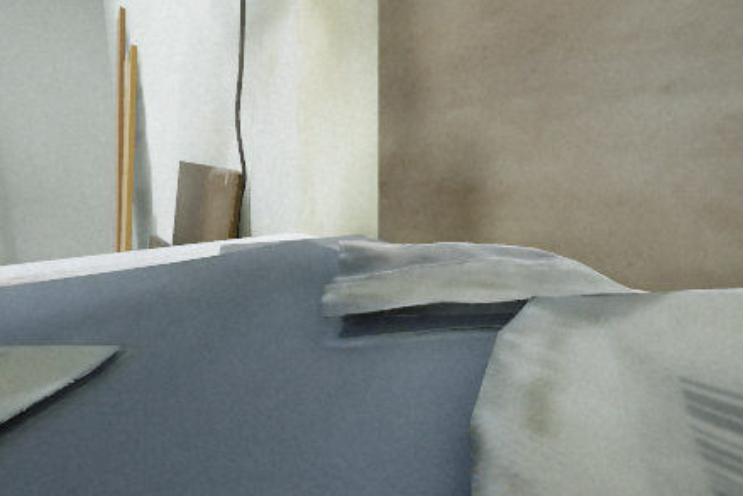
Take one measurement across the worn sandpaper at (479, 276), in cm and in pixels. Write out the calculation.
Physical span ~ 11.4 cm
Endpoints: (331, 279), (602, 274)
Span in pixels = sqrt((602 - 331)**2 + (279 - 274)**2) = 271 px
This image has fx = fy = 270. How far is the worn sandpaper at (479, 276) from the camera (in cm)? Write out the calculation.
Distance = focal length * physical span / span in pixels = 270 * 11.4 / 271 = 11.4 cm
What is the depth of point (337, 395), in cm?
6.1
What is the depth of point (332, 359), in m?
0.074
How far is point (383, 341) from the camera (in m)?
0.083
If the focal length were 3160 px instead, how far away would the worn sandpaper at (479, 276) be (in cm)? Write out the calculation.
Distance = focal length * physical span / span in pixels = 3160 * 11.4 / 271 = 132.9 cm
